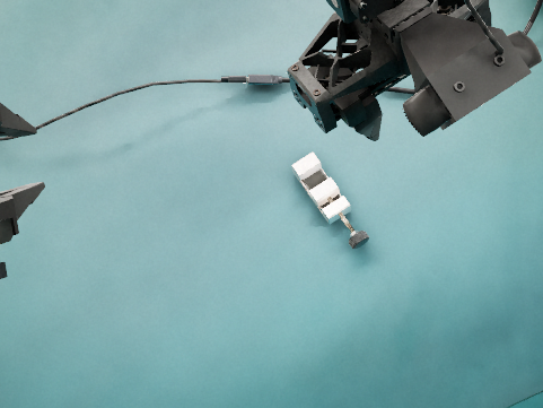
### How far into the scene is the white block holder at (335, 210), counting from the camera (centimetres)? Digits only.
74.8

### What distance is the black connector at (265, 78) from the camera at (centimetres)? Digits only.
80.4

### How much distance separates the camera from the point at (112, 124) (centimetres)? Digits only.
83.0

### I'm wondering how far the point at (353, 267) is from the black connector at (265, 78). (Unit: centimetres) Digits only.
21.1

### I need the actual distance from the point at (200, 137) to the white block holder at (335, 210), not the on-screen one. (Unit: centimetres) Digits only.
16.5

